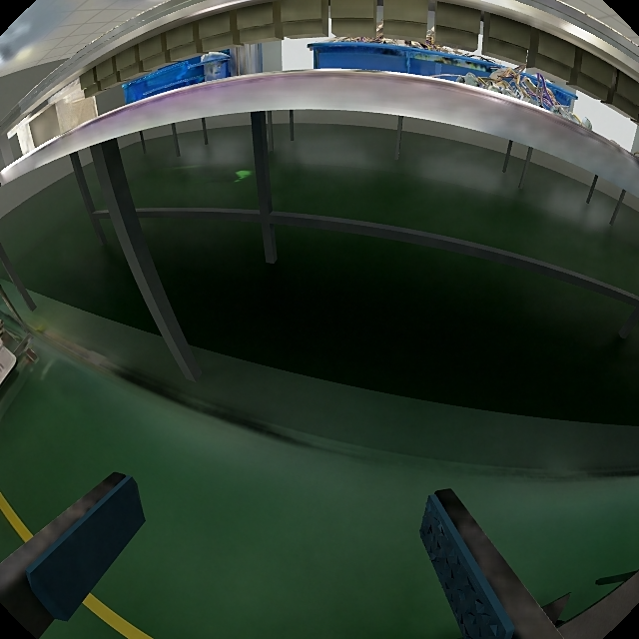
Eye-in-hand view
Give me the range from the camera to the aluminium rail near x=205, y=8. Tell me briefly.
In camera coordinates, the aluminium rail near x=205, y=8 has a depth of 16.0 centimetres.
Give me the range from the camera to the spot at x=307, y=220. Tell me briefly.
In camera coordinates, the spot at x=307, y=220 has a depth of 111.8 centimetres.
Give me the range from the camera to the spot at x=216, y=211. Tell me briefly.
In camera coordinates, the spot at x=216, y=211 has a depth of 120.1 centimetres.
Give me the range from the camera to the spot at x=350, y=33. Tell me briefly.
In camera coordinates, the spot at x=350, y=33 has a depth of 19.3 centimetres.
